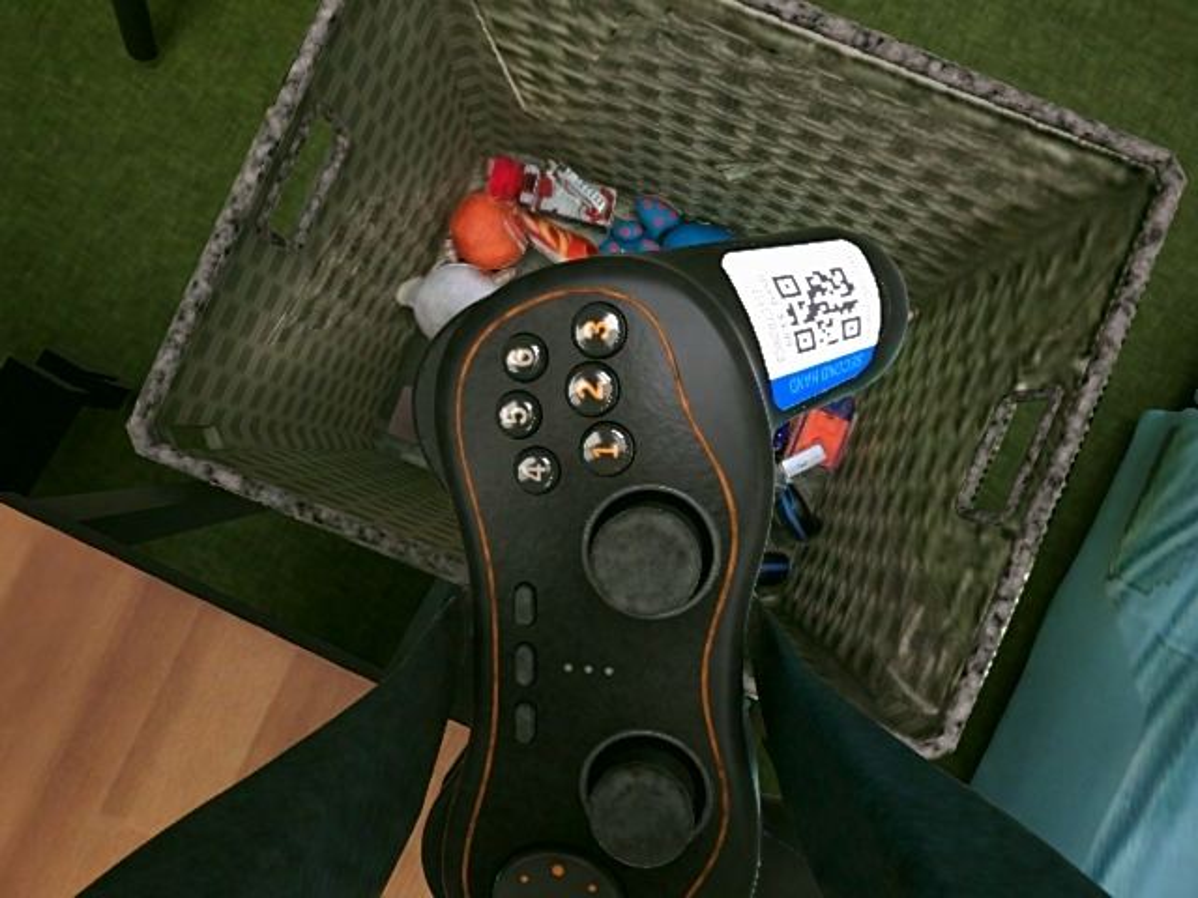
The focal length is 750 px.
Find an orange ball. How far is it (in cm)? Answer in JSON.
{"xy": [489, 227], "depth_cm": 70.9}
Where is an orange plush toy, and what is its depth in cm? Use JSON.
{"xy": [545, 242], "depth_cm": 68.2}
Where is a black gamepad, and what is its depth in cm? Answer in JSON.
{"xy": [641, 448], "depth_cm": 12.0}
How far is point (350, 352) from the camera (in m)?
0.649
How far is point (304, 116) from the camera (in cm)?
46.4
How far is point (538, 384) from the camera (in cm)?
12.2
